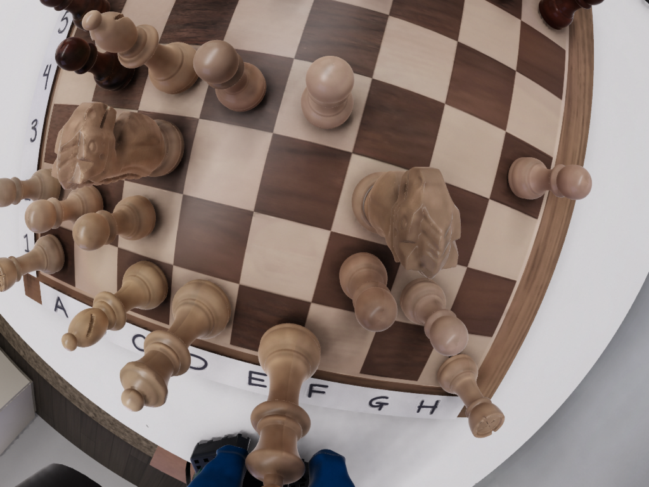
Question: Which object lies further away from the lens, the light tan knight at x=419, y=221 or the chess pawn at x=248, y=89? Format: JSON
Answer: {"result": "chess pawn"}

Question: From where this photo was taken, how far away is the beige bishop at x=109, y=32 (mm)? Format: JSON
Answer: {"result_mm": 65}

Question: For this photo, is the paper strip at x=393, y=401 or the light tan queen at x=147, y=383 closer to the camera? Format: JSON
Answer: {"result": "light tan queen"}

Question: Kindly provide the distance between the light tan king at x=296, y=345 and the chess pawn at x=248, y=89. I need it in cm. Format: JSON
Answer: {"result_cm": 11.8}

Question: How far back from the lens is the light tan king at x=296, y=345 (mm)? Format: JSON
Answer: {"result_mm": 134}

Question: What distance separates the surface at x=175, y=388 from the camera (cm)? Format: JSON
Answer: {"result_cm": 18.7}

